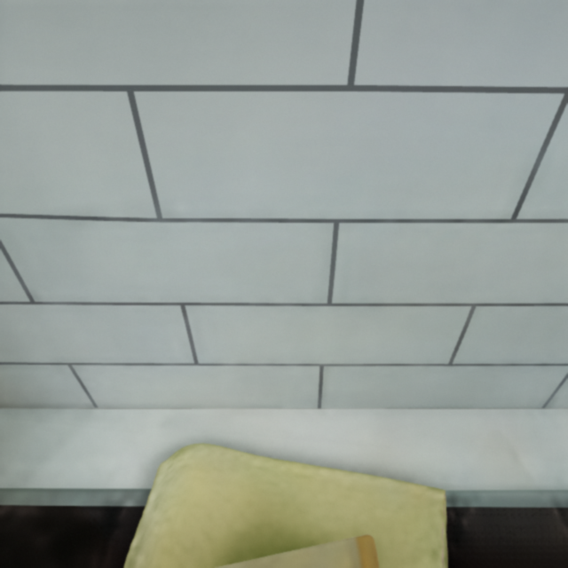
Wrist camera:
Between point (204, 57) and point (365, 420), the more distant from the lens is point (365, 420).
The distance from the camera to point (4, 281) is 16 cm.
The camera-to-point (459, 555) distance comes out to 18 cm.
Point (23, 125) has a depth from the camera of 12 cm.
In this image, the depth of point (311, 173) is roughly 13 cm.
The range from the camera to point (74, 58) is 11 cm.
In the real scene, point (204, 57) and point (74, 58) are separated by 3 cm, point to point.
